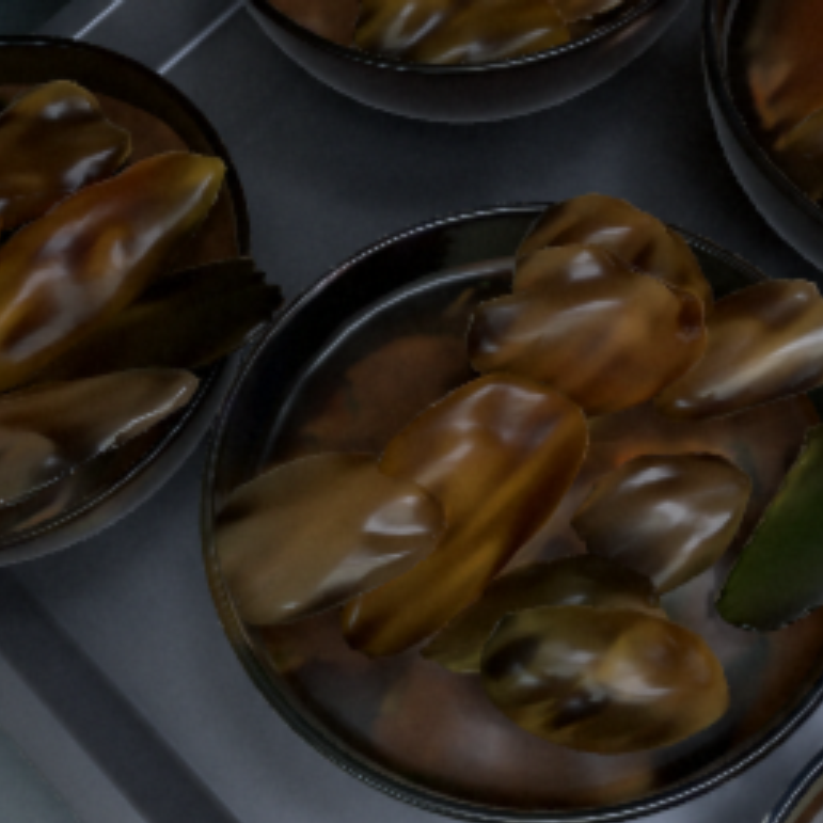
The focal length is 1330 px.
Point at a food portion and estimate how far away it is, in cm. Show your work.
Pixel: (485, 549)
Endpoints: (314, 355), (816, 656)
Size in pixels = sqrt((816 - 314)^2 + (656 - 355)^2) = 585 px
Actual size ≈ 9.9 cm
Depth = focal length * actual size / size in pixels = 1330 * 9.9 / 585 = 22.5 cm
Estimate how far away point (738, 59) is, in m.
0.25
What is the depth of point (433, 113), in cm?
26.3
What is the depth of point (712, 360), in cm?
21.7
